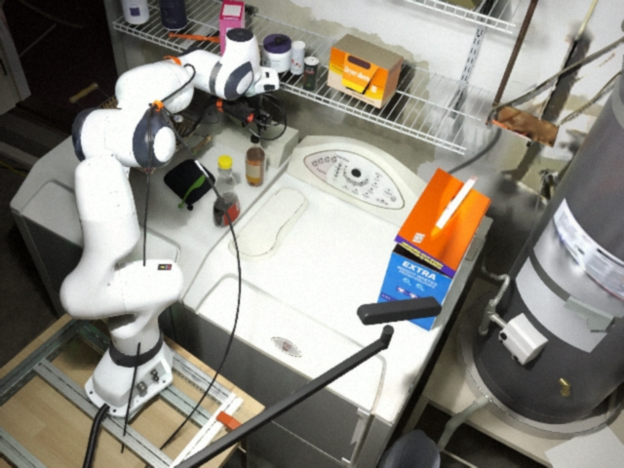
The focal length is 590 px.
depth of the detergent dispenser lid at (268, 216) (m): 1.82
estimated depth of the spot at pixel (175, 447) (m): 1.45
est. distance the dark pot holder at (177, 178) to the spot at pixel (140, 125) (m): 0.79
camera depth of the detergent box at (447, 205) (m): 1.53
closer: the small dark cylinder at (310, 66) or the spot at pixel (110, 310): spot at pixel (110, 310)
